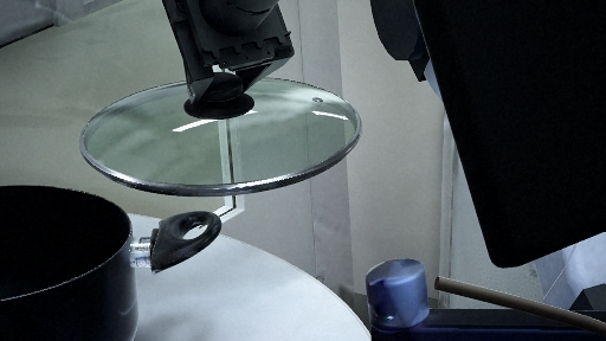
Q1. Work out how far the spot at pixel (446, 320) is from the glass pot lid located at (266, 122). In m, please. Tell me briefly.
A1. About 0.82 meters, straight-line.

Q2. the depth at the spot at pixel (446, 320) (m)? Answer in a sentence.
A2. The camera is 0.85 meters from the spot at pixel (446, 320).

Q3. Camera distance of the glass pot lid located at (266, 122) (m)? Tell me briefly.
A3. Maybe 1.66 meters.

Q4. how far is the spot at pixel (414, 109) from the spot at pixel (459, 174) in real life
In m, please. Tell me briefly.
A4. Straight line: 0.13 meters.

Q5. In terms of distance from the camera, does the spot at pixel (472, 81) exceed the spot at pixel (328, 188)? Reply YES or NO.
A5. NO.

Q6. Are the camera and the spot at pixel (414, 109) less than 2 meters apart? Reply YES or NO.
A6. NO.

